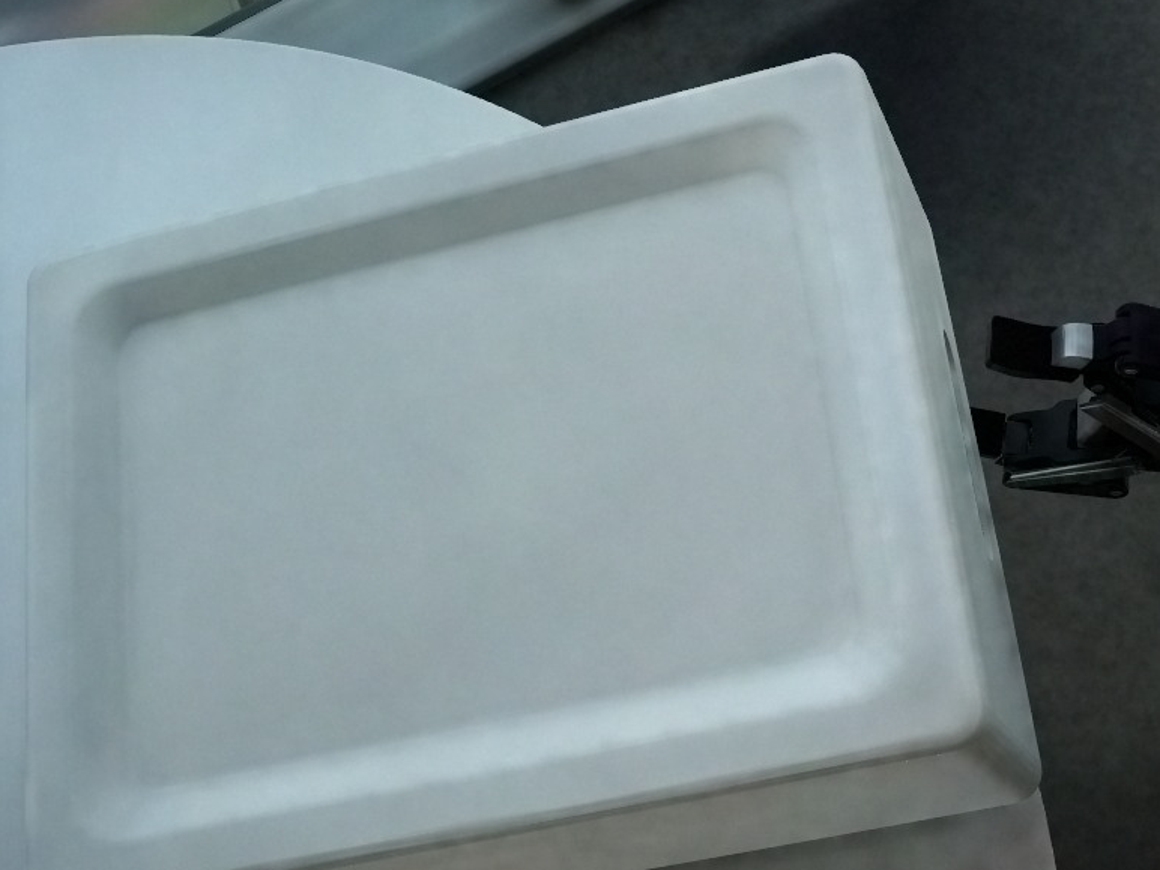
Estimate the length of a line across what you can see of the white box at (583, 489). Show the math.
Physical size ≈ 36.8 cm
Edges: (25, 591), (971, 419)
Size in the image = √((971 - 25)² + (591 - 419)²) = 962 px
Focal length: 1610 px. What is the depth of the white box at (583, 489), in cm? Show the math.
Distance from the camera = focal length × physical size / size in the image = 1610 × 36.8 / 962 = 61.6 cm
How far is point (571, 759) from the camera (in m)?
0.554
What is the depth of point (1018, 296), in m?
1.580
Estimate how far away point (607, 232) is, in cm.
62.5
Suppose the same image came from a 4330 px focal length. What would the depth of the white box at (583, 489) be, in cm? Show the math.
Distance from the camera = focal length × physical size / size in the image = 4330 × 36.8 / 962 = 165.6 cm
